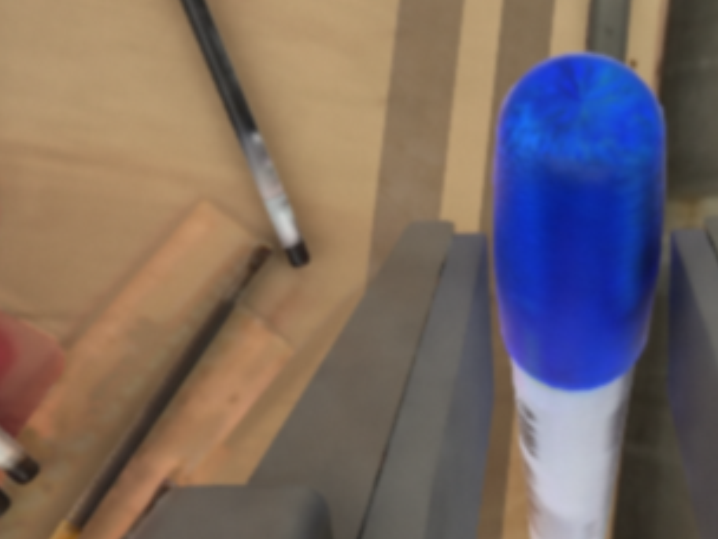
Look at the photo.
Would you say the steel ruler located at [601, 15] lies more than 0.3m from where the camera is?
yes
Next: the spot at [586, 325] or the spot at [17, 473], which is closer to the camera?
the spot at [586, 325]
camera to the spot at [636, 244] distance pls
0.071m
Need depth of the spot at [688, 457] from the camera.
0.073m
